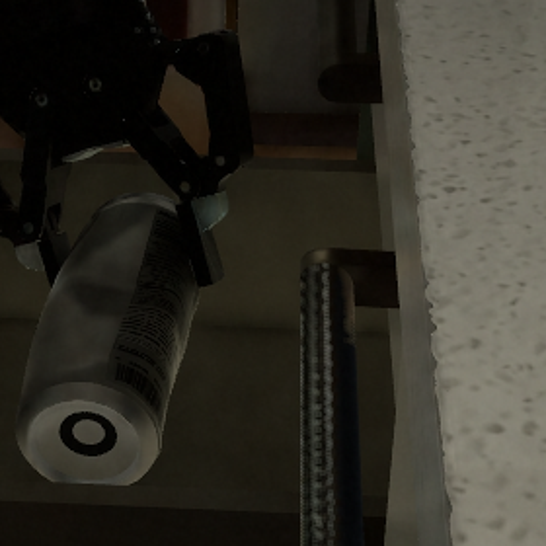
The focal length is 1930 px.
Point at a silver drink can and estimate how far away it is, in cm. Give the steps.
Pixel: (98, 348)
Edge pixels: (39, 320), (183, 357)
Size in pixels = sqrt((183 - 39)**2 + (357 - 320)**2) = 149 px
Actual size ~ 6.1 cm
Distance from the camera = focal length * actual size / size in pixels = 1930 * 6.1 / 149 = 79.0 cm
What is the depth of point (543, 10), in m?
0.510
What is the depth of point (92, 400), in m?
0.734
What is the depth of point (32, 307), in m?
0.957
